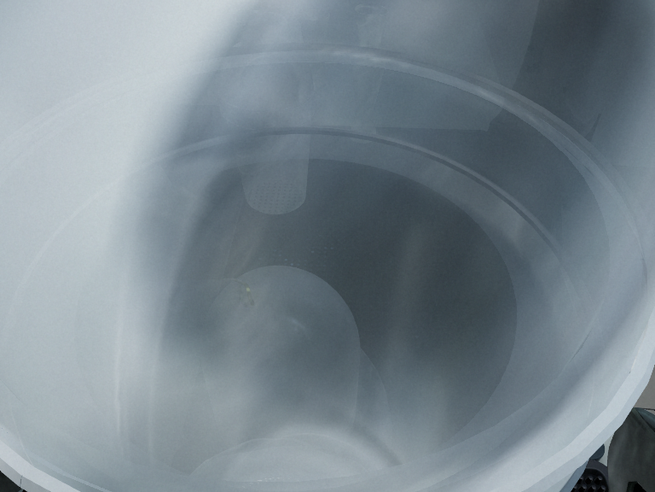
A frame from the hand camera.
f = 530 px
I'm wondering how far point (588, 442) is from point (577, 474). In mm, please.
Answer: I get 21 mm.
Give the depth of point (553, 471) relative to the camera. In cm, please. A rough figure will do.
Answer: Roughly 4 cm.
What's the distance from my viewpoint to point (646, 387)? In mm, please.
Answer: It's roughly 1454 mm from the lens.
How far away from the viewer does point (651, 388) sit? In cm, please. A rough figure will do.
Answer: Roughly 145 cm from the viewpoint.
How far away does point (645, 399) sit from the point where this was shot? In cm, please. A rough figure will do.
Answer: Depth: 143 cm.
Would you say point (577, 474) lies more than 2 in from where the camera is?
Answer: yes
